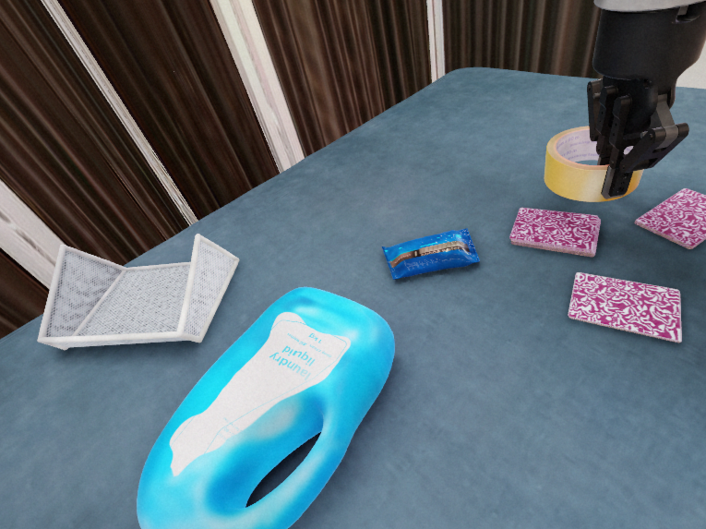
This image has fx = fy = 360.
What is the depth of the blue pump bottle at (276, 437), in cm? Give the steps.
Real size: about 13.5 cm
Endpoints: (197, 382), (331, 476)
Apparent size = sqrt((331 - 197)^2 + (476 - 382)^2) = 164 px
Distance from the camera = focal length * real size / apparent size = 360 * 13.5 / 164 = 29.6 cm
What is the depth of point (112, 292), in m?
0.538
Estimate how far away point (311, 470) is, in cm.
26.0
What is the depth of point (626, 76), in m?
0.289
